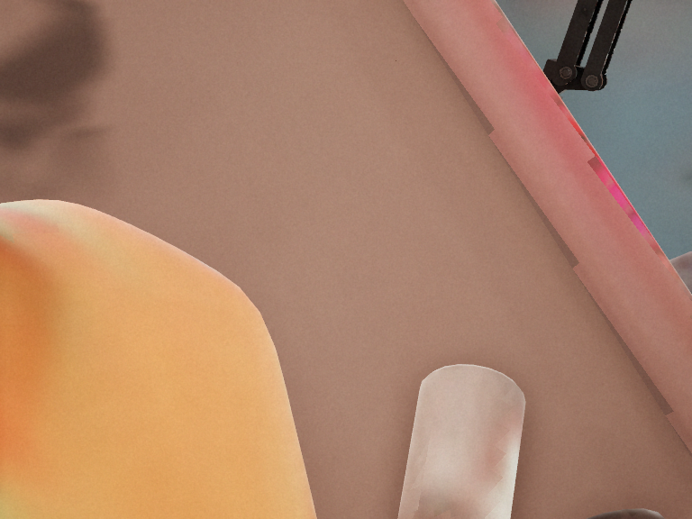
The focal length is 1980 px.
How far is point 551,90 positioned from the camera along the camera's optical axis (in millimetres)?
455

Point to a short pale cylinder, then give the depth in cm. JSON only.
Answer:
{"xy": [476, 475], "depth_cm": 42.2}

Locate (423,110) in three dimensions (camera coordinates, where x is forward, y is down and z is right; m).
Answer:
(0.510, -0.038, 0.020)

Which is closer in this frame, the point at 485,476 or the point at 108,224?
the point at 108,224

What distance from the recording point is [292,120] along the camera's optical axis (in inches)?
20.10

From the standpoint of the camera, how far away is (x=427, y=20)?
523 mm

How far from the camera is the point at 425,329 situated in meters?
0.47

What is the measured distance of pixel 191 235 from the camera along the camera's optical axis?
491 millimetres

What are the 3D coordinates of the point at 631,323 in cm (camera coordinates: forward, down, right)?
(45.8, 1.5, 6.6)

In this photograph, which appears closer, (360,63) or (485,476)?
(485,476)

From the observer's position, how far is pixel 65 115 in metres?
0.52

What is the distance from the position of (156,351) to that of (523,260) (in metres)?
0.16

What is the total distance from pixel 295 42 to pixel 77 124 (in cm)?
6.2

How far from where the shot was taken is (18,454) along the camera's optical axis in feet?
0.96

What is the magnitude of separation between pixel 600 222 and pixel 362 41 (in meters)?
0.10

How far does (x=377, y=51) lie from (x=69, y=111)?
8.2cm

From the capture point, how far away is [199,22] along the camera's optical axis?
1.744 ft

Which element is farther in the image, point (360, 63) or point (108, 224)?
point (360, 63)
